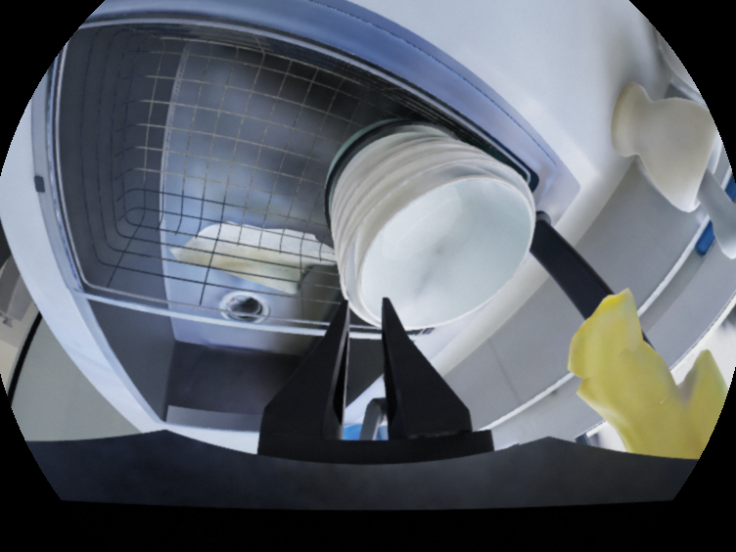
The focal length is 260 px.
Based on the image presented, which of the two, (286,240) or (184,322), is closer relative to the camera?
(286,240)

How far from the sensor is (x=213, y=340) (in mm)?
538

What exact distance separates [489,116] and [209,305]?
1.775 ft

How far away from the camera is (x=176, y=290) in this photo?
0.41m

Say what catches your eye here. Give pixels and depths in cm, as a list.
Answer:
- bowl (412, 137): 13.9 cm
- sink dish rack (516, 139): 14.1 cm

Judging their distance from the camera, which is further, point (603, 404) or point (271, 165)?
point (271, 165)

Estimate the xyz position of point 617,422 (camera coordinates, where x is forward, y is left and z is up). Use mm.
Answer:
(61, -104, -61)

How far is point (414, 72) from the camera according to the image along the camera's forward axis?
10.4 centimetres

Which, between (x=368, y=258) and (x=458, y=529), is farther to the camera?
(x=368, y=258)

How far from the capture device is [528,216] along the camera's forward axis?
5.30 inches

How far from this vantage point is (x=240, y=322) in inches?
7.94

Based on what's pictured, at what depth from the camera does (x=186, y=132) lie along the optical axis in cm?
24.6

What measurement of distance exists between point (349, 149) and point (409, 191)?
2.91 inches

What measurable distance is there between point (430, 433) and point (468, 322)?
0.27m

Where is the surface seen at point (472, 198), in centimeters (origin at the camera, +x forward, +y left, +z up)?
(17.1, -7.4, 5.5)

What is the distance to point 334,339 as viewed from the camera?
10.2 centimetres

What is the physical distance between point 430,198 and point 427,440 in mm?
152

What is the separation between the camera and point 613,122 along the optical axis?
0.445ft
